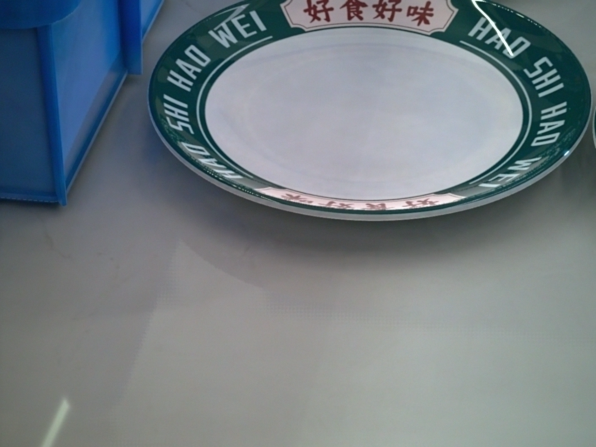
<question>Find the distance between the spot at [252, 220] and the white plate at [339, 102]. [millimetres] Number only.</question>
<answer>80</answer>
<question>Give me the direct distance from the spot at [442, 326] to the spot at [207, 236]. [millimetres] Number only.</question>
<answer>100</answer>
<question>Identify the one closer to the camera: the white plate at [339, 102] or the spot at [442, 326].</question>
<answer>spot at [442, 326]</answer>
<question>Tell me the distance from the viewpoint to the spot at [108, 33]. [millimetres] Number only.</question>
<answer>592</answer>
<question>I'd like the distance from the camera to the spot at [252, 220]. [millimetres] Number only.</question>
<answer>543</answer>
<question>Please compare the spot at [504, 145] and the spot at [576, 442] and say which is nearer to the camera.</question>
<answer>spot at [576, 442]</answer>
